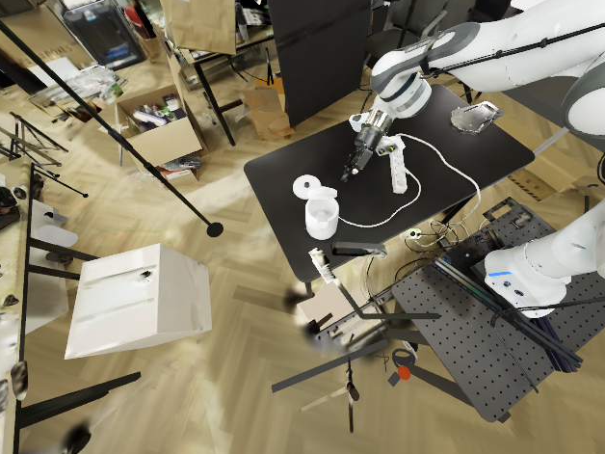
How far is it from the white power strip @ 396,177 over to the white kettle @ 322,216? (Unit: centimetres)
39.0 centimeters
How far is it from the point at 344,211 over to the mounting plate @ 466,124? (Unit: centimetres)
83.0 centimeters
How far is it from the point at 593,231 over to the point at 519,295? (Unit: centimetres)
27.0 centimeters
